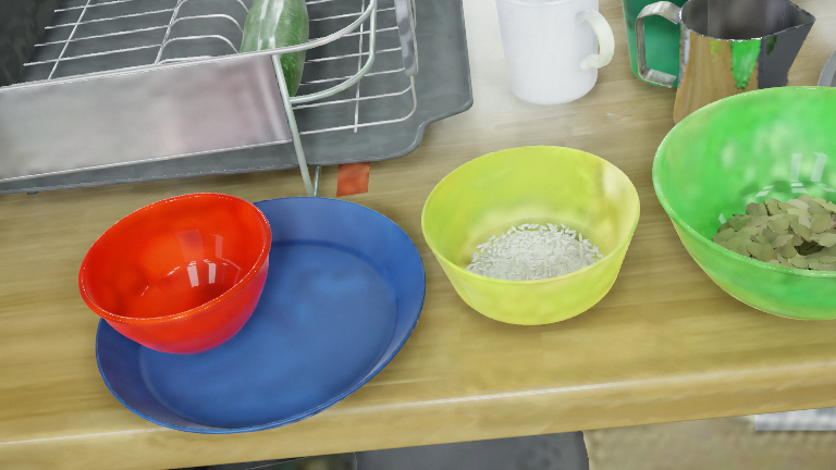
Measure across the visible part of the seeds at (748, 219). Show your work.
True size ≈ 2.7 cm
Edge pixels: (719, 227), (768, 215)
Size in pixels = √((768 − 719)² + (227 − 215)²) = 50 px
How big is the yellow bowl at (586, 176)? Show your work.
True size ≈ 11.8 cm
Edge pixels: (430, 192), (620, 266)
Size in pixels = √((620 − 430)² + (266 − 192)²) = 204 px
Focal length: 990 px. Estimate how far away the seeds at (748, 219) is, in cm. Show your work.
Depth = focal length × true size ÷ size in pixels = 990 × 2.7 ÷ 50 = 53.5 cm
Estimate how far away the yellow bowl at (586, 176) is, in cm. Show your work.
Depth = focal length × true size ÷ size in pixels = 990 × 11.8 ÷ 204 = 57.3 cm
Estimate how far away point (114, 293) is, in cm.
56.8
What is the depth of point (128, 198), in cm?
69.5
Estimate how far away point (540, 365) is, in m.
0.520
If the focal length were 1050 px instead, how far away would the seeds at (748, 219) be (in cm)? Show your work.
Depth = focal length × true size ÷ size in pixels = 1050 × 2.7 ÷ 50 = 56.7 cm
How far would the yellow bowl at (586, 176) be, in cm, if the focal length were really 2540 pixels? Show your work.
Depth = focal length × true size ÷ size in pixels = 2540 × 11.8 ÷ 204 = 146.9 cm
